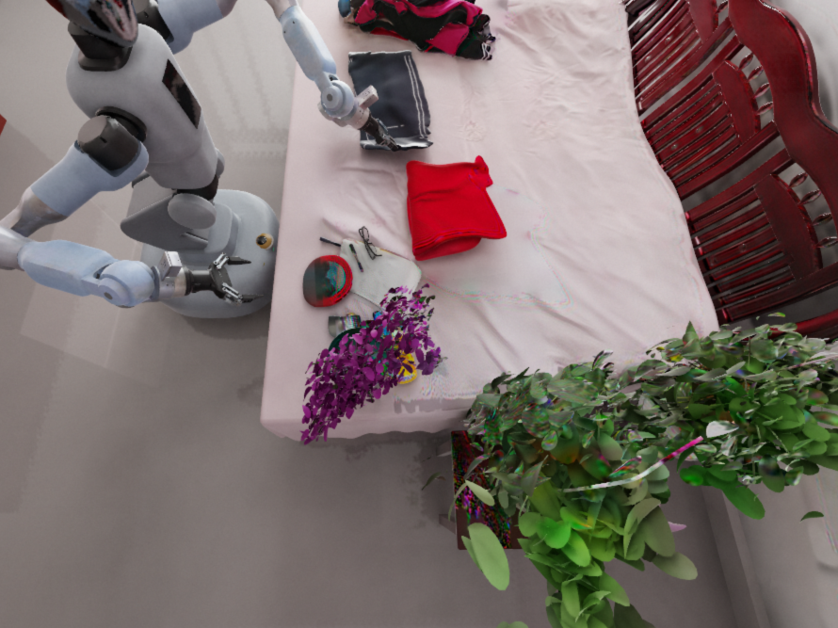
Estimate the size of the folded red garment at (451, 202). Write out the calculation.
Physical span ~ 28.7 cm
Endpoints: (407, 212), (488, 195)
Apparent span = sqrt((488 - 407)**2 + (212 - 195)**2) = 83 px
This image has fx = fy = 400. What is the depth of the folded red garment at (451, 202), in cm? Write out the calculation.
Depth = focal length * physical span / apparent span = 400 * 28.7 / 83 = 138.3 cm
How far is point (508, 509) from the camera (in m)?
0.92
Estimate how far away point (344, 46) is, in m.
1.72
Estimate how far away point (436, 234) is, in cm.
131.3
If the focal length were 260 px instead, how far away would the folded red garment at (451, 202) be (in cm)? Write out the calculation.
Depth = focal length * physical span / apparent span = 260 * 28.7 / 83 = 89.9 cm
